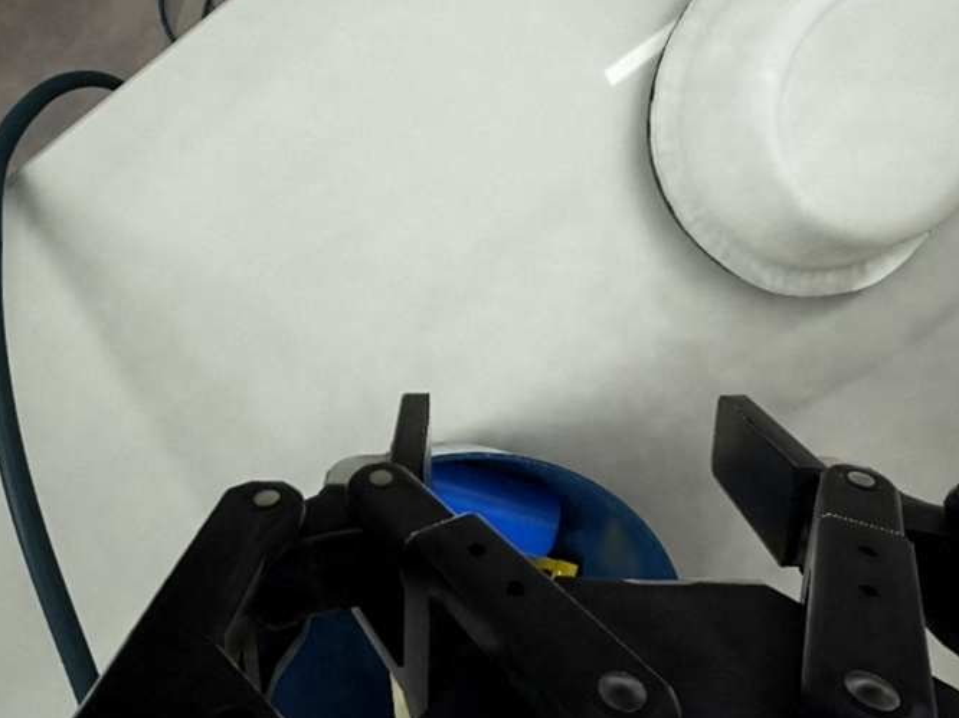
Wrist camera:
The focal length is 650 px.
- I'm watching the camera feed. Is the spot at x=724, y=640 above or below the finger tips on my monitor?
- Below
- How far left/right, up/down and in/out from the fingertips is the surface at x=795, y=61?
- Right: 9.3 cm, up: 9.6 cm, forward: 8.6 cm
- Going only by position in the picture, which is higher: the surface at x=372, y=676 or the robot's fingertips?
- The robot's fingertips
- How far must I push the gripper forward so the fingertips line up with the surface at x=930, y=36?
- 9.2 cm
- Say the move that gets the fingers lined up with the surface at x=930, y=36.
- Right: 14.4 cm, up: 10.5 cm
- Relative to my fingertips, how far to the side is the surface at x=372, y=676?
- Left: 6.6 cm
